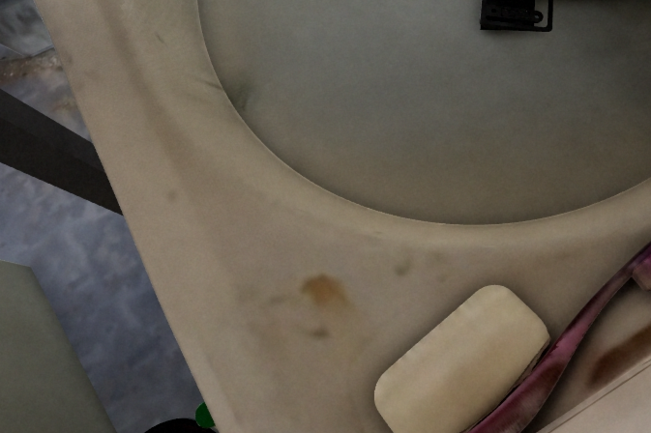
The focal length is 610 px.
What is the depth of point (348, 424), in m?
0.28
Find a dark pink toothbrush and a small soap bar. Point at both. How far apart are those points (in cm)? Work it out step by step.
Dark pink toothbrush: at (513, 411), depth ≈ 25.2 cm
Small soap bar: at (440, 362), depth ≈ 27.6 cm
Gap across the image ≈ 3.2 cm
Depth gap = 27.6 - 25.2 = 2.4 cm
Total distance = sqrt(gap across the image^2 + depth gap^2) = sqrt(3.2^2 + 2.4^2) = 4.0 cm
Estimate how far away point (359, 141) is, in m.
0.41
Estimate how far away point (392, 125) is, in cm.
40.7
